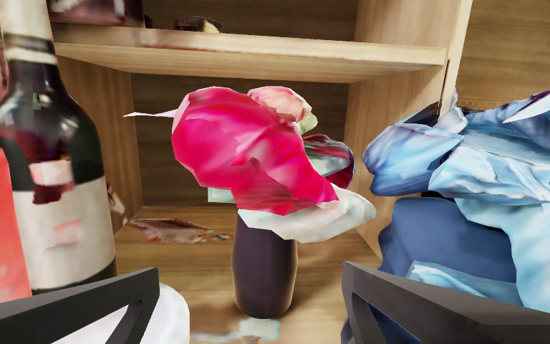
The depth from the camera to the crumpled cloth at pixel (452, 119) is 0.239 metres.
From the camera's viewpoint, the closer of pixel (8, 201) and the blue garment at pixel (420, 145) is pixel (8, 201).
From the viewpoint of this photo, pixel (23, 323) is 0.056 metres away.
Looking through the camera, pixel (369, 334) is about 0.091 metres away.
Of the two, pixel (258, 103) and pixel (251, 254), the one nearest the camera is pixel (258, 103).
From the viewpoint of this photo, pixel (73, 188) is 0.196 metres away.
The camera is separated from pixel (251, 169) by 0.141 metres.
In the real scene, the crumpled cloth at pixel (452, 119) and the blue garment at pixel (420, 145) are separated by 0.055 metres, point to point.
